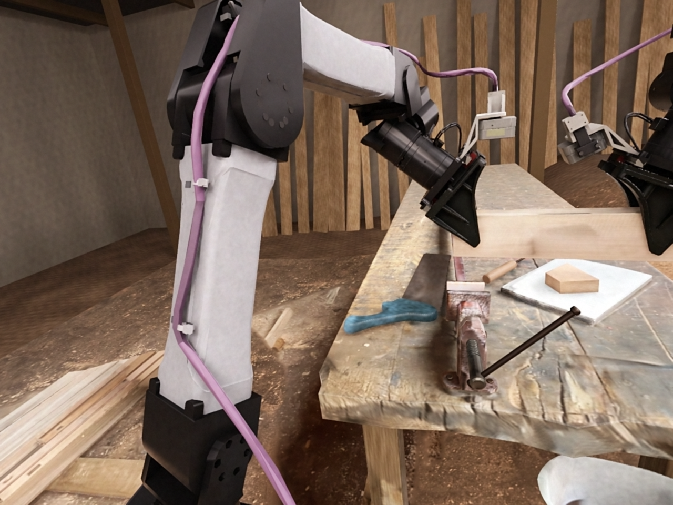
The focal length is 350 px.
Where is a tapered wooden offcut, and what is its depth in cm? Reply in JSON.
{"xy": [568, 281], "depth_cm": 63.6}
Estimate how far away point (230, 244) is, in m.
0.265
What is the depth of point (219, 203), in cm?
25.3
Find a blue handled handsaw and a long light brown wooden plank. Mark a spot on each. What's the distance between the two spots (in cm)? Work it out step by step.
Blue handled handsaw: at (430, 269), depth ≈ 84.8 cm
Long light brown wooden plank: at (550, 241), depth ≈ 46.8 cm
Offset in the image plane ≈ 8.0 cm
Depth offset = 84.8 - 46.8 = 38.0 cm
Total distance = √(offset in the image plane² + depth offset²) = √(8.0² + 38.0²) = 38.8 cm
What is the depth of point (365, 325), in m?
0.635
